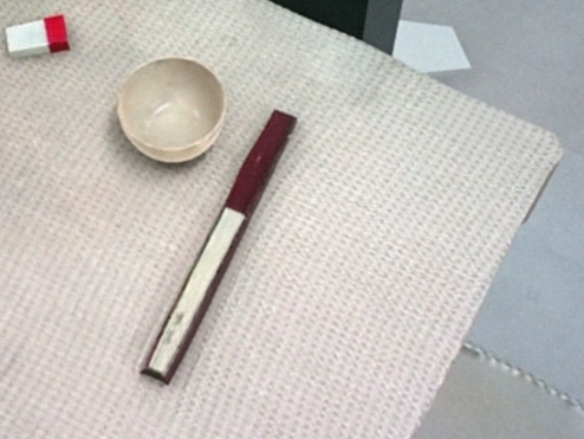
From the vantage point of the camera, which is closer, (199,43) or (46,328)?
(46,328)

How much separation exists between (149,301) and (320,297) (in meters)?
0.176

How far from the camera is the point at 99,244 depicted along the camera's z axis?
1.178 m

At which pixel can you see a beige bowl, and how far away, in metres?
[186,105], 1.246 metres

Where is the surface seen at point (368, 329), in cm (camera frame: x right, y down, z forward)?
(7.7, 11.2, 114.5)

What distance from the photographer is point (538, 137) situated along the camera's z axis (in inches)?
49.24

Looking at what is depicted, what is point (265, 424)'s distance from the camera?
1099mm

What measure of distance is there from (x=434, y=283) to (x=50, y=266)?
40.0 centimetres

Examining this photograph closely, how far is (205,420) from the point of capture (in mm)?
1098

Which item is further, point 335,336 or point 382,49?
point 382,49

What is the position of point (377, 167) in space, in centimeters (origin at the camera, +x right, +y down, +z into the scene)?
(9.3, -5.7, 122.8)

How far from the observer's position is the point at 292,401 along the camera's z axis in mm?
1110

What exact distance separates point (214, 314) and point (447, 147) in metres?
0.320

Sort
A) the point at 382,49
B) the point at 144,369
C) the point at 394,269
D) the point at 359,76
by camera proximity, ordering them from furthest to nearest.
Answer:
1. the point at 382,49
2. the point at 359,76
3. the point at 394,269
4. the point at 144,369

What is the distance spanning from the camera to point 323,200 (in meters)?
1.208

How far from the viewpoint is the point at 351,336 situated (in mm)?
1142

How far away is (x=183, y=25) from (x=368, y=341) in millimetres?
434

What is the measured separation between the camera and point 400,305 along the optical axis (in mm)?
1158

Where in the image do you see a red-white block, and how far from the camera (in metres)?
(32,37), 1.270 metres
